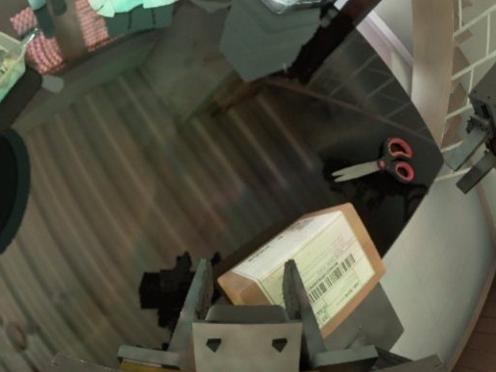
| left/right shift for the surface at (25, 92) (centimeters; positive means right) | -30.1 |
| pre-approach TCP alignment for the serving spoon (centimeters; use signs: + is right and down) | -29.2, -22.6 |
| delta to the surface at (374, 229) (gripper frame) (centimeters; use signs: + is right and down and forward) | 18.7, 6.1, 17.1 |
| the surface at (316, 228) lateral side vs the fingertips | right |
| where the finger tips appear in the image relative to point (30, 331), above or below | above |
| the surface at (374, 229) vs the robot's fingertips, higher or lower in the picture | higher |
